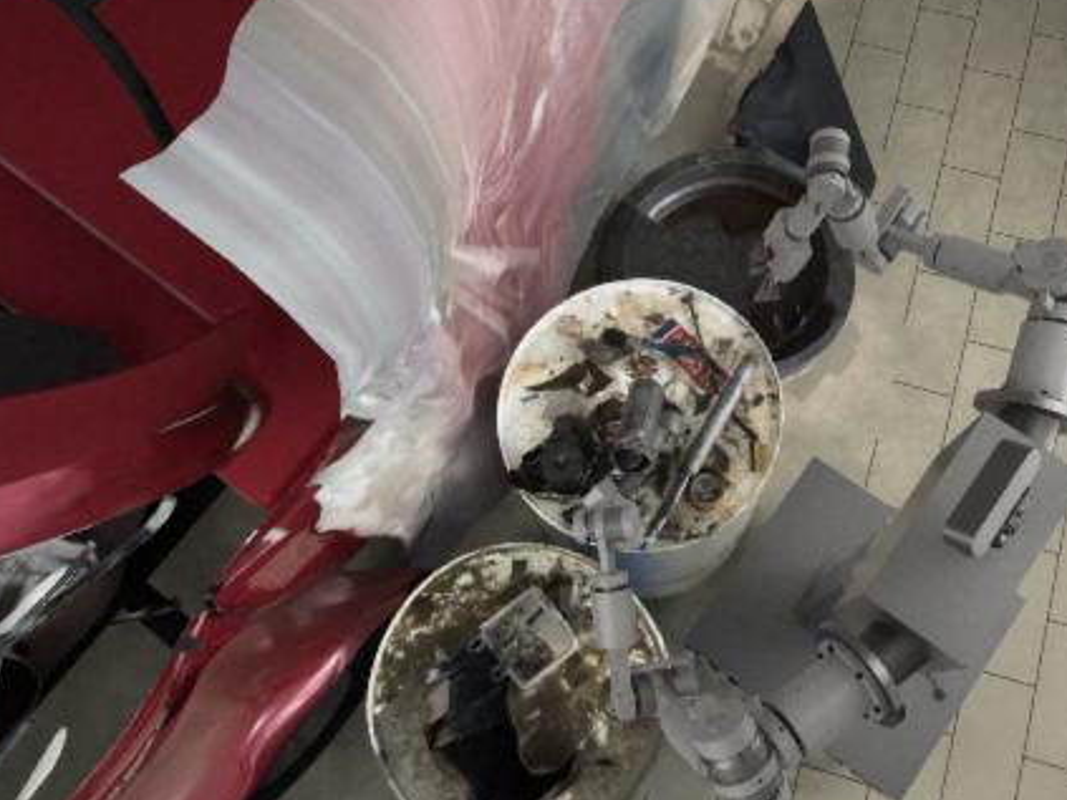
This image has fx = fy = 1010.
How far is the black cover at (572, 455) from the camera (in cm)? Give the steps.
Actual size ≈ 17.9 cm
Endpoints: (539, 499), (593, 429)
Size in the image = √((593 - 539)² + (499 - 429)²) = 88 px
Depth = focal length × actual size / size in the image = 1010 × 17.9 / 88 = 205.4 cm
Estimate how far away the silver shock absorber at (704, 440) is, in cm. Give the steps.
Actual size ≈ 48.5 cm
Endpoints: (641, 549), (758, 348)
Size in the image = √((758 - 641)² + (549 - 348)²) = 233 px
Depth = focal length × actual size / size in the image = 1010 × 48.5 / 233 = 210.2 cm
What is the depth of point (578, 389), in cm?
212.1
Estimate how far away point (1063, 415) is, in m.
1.441
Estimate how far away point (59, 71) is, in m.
2.036
